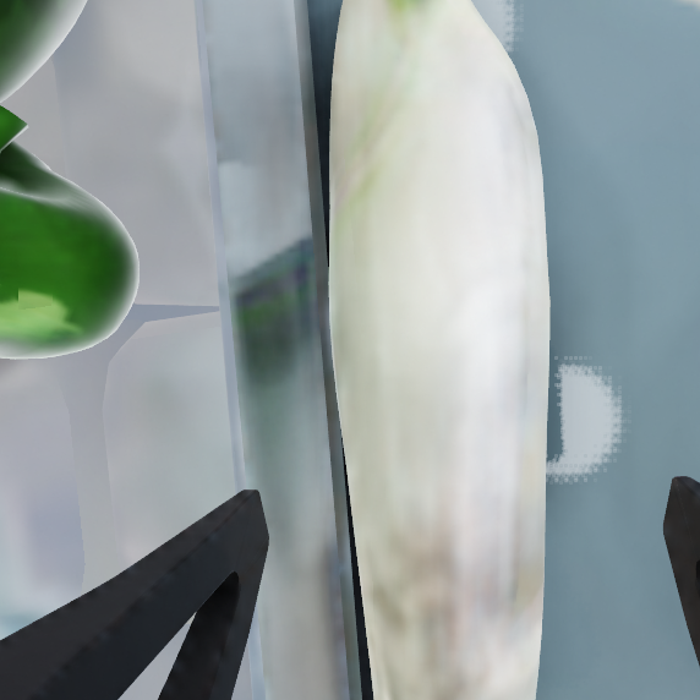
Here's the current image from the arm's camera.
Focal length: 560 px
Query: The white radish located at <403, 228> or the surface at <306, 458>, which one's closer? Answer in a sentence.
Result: The nearer one is the white radish located at <403, 228>.
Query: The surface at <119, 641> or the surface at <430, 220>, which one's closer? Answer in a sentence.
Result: The nearer one is the surface at <119, 641>.
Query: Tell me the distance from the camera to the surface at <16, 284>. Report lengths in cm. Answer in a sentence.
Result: It's about 13.4 centimetres away.
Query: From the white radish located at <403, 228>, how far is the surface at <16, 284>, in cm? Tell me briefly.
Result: About 8.4 centimetres.
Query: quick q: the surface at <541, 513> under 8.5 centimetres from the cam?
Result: no
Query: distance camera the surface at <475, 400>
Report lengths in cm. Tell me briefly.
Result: 13.3 centimetres, roughly.
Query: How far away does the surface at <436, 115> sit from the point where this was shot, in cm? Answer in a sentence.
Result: I'd say 13.3 centimetres.
